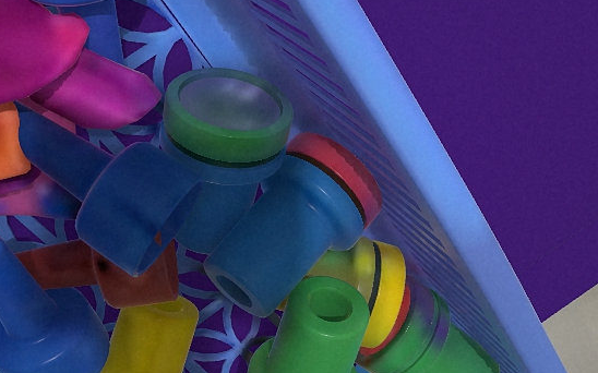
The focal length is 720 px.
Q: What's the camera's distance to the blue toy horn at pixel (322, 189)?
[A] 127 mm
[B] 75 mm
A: A
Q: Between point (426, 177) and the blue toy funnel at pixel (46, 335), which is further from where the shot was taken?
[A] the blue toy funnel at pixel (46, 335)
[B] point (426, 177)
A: A
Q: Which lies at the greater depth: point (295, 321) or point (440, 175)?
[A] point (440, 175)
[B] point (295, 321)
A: B
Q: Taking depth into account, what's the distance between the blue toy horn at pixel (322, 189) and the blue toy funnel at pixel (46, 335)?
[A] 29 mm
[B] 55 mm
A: B
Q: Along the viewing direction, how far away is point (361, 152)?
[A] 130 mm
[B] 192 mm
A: A
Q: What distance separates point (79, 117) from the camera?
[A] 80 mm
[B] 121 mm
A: B
